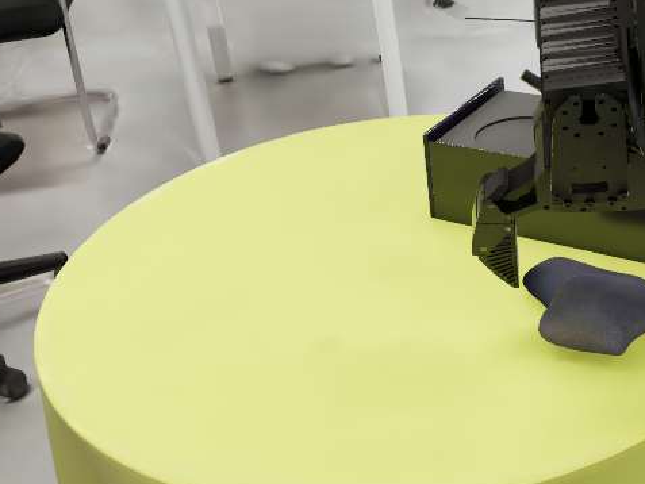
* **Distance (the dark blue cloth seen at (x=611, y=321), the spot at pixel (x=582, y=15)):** 10.3 inches.
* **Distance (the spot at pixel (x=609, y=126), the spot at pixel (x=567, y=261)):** 12.4 inches.
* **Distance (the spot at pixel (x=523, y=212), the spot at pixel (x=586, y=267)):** 6.6 inches.
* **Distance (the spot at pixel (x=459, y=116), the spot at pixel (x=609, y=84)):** 18.5 inches.
